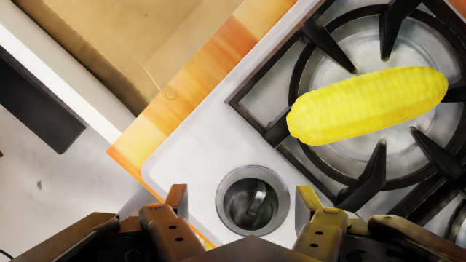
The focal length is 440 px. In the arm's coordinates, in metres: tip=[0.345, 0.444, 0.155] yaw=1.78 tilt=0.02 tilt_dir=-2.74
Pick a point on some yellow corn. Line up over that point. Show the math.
Yellow corn: at (401, 102)
Going straight down, the gripper lands at: (239, 163)
Gap right in the picture ≈ 0.085 m
Gap up in the picture ≈ 0.045 m
Picture right, in the arm's axes = (cos(yaw), sin(yaw)) = (cos(1.78), sin(1.78)) = (-0.208, 0.978)
Picture up, in the arm's axes = (-sin(yaw), cos(yaw)) = (-0.978, -0.208)
Move = gap right × picture right + gap up × picture up = 0.085 × (-0.208, 0.978) + 0.045 × (-0.978, -0.208) = (-0.062, 0.074) m
Goal = tip + move = (0.345, 0.444) + (-0.062, 0.074) = (0.283, 0.518) m
Distance to move = √((-0.062)² + 0.074²) = 0.097 m
Lined up before the move (within 0.02 m)? 0.097 ≥ 0.02, so no
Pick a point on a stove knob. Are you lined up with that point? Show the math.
Stove knob: at (250, 204)
Going straight down, the gripper lands at: (239, 163)
Gap right in the picture ≈ 0.007 m
Gap up in the picture ≈ -0.022 m
Picture right, in the arm's axes = (cos(yaw), sin(yaw)) = (cos(1.78), sin(1.78)) = (-0.208, 0.978)
Picture up, in the arm's axes = (-sin(yaw), cos(yaw)) = (-0.978, -0.208)
Move = gap right × picture right + gap up × picture up = 0.007 × (-0.208, 0.978) + (-0.022) × (-0.978, -0.208) = (0.020, 0.011) m
Goal = tip + move = (0.345, 0.444) + (0.020, 0.011) = (0.365, 0.455) m
Distance to move = √(0.020² + 0.011²) = 0.023 m
Lined up (within 0.02 m)? 0.023 ≥ 0.02, so no
